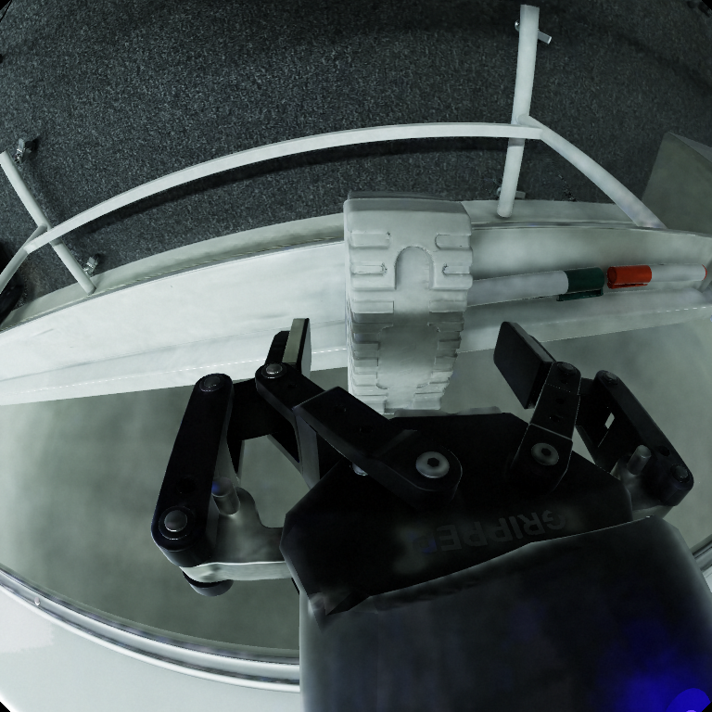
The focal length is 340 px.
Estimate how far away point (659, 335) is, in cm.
53.3
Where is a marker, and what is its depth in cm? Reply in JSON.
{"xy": [527, 285], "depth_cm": 21.0}
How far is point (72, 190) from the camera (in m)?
0.663
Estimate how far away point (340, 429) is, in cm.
7.3
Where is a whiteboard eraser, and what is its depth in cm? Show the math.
Pixel: (399, 368)
Edge pixels: (345, 303), (467, 301)
Size in the image = sqrt((467 - 345)^2 + (303 - 301)^2) = 122 px
Actual size: about 5.8 cm
Depth = focal length * actual size / size in the image = 340 * 5.8 / 122 = 16.2 cm
